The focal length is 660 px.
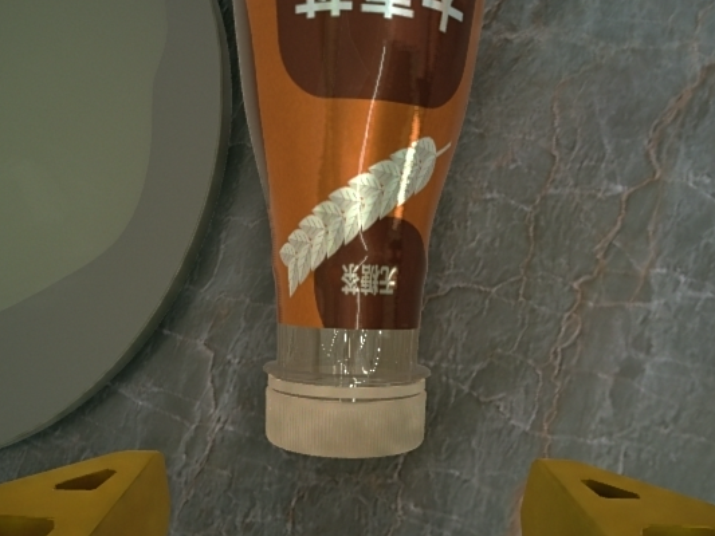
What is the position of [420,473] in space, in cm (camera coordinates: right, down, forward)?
(1.6, 5.3, 16.7)

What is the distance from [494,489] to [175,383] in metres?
0.093

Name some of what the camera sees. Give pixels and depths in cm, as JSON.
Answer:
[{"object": "brown plastic bottle", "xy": [357, 198], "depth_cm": 13.6}]

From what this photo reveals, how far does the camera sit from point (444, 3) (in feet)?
0.442

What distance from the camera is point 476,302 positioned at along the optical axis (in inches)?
6.68

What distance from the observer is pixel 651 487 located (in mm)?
81

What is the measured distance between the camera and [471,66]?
0.148 m

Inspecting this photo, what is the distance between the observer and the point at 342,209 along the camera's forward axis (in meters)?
0.137

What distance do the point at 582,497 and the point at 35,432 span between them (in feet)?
0.554

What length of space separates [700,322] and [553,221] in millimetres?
42

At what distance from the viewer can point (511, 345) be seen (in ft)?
0.544

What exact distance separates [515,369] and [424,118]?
6.8cm

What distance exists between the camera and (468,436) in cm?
16.6

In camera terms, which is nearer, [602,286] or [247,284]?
[602,286]

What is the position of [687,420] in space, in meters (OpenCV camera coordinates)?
(0.078, 0.036, 0.154)

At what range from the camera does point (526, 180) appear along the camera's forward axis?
17.1cm

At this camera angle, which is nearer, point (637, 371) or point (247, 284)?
point (637, 371)

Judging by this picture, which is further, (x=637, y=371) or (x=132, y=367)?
(x=132, y=367)
